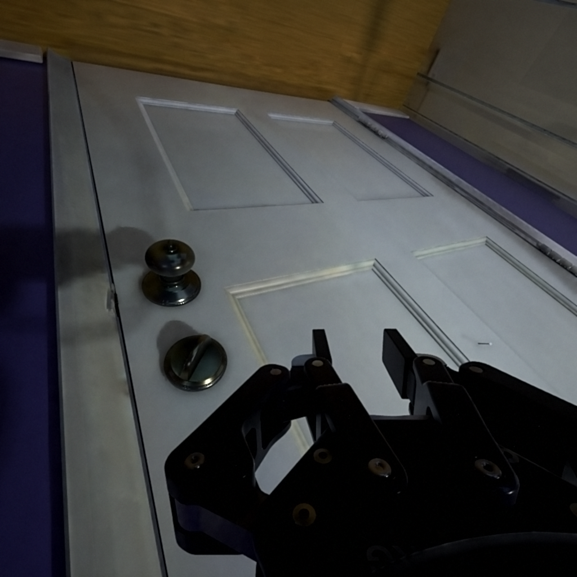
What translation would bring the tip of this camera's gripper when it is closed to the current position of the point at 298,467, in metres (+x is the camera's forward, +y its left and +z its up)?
(-0.093, 0.035, -0.015)

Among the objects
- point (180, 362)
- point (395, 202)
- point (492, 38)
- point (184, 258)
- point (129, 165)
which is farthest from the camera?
point (492, 38)

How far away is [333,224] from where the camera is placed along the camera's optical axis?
1.826 ft

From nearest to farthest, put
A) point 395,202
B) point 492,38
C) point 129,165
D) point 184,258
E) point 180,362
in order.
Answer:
point 180,362, point 184,258, point 129,165, point 395,202, point 492,38

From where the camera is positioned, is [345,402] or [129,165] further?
[129,165]

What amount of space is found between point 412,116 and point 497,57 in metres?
0.366

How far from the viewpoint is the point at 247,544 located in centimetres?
6.8

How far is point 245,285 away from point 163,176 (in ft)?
0.962

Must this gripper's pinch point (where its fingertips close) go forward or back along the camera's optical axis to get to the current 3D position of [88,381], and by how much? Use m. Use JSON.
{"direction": "forward", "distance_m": 0.082}

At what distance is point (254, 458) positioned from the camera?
100 millimetres

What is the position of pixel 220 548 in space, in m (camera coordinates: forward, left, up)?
(0.076, 0.018, -0.070)

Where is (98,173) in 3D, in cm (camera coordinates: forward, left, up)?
(48.0, 31.8, 19.3)

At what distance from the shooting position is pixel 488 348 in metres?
0.428

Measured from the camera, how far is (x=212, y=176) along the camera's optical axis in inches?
23.11

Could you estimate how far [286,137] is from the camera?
2.668 ft

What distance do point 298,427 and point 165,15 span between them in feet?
3.713

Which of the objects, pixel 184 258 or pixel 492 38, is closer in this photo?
pixel 184 258

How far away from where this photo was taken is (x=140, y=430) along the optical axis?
11.19 inches

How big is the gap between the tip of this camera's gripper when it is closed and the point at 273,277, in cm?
25.9

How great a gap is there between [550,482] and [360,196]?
68.8cm

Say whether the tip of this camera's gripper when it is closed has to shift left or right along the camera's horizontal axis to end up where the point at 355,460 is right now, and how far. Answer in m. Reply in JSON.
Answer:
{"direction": "left", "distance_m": 0.022}

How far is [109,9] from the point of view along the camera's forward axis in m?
0.767

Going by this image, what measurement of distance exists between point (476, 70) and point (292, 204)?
1169mm

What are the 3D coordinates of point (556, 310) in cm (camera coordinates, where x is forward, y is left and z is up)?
(56.3, -52.9, -4.4)

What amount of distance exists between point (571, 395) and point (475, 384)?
0.478 meters

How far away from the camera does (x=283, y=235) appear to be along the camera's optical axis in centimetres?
49.1
